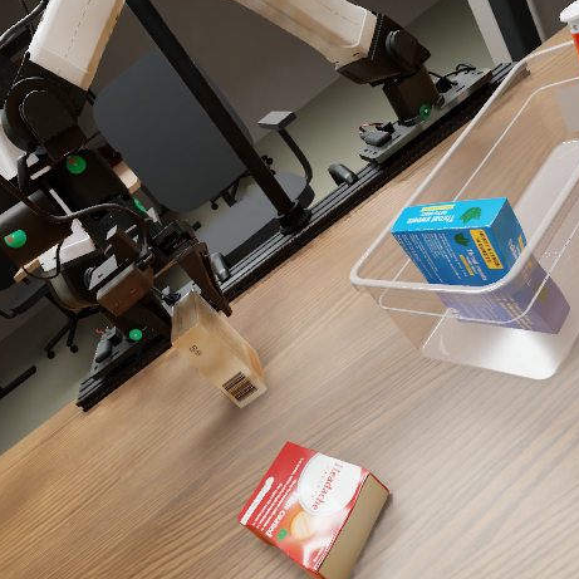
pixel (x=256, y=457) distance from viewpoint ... 44cm
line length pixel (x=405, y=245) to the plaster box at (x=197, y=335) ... 21cm
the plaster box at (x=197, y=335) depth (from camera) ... 47cm
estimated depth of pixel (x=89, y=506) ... 54cm
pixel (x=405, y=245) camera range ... 36cm
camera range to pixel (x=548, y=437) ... 30cm
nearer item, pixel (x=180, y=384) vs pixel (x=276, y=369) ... pixel (x=276, y=369)
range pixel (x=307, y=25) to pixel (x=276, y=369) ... 40cm
